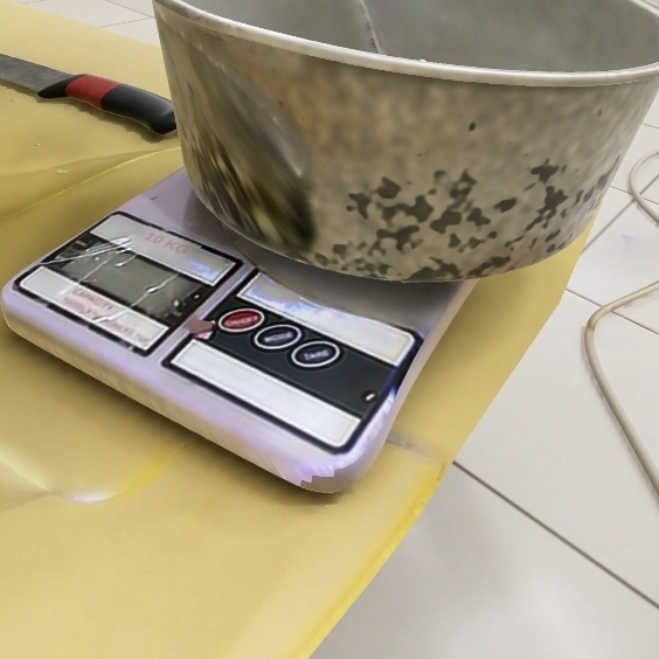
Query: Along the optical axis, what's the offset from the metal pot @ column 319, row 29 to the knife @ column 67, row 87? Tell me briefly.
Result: 8.2cm, approximately.
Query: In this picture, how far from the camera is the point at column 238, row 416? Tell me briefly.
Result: Depth: 17.3cm.
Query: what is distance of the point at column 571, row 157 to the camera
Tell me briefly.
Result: Its depth is about 17.0cm.
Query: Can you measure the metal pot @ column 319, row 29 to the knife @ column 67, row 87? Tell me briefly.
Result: Approximately 19.5cm.
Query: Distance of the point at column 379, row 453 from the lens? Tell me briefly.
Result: Around 18.7cm.
